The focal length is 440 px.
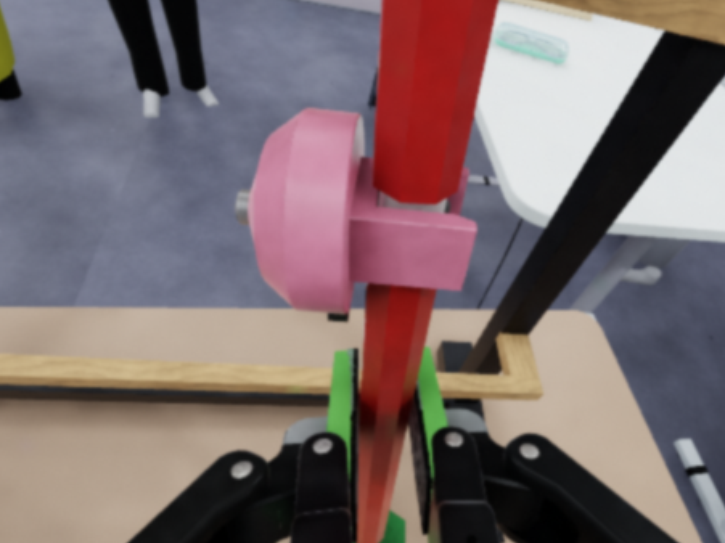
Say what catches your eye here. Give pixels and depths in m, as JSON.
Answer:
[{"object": "bell", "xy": [333, 241], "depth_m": 0.073}]

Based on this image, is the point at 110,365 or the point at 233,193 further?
the point at 233,193

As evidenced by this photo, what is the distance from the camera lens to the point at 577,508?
0.089 metres

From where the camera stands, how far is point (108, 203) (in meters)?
1.753

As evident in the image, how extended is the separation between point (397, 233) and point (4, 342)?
16.96 inches

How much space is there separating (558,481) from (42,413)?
388 mm

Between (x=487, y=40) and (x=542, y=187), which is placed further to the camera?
(x=542, y=187)

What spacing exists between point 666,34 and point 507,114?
0.615 m

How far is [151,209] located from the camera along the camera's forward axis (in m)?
1.757

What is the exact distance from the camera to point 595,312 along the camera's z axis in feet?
5.479

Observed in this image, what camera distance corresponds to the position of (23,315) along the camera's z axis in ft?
1.344

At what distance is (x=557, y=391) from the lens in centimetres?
41.0

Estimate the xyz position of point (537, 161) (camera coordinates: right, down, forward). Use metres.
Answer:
(0.273, -0.167, 0.650)

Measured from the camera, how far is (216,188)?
1870 millimetres

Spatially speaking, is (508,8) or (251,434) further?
(508,8)

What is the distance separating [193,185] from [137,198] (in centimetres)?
20.2

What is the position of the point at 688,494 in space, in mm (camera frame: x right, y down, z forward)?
(1037, 706, 1231)

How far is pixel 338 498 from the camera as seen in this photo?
0.316ft
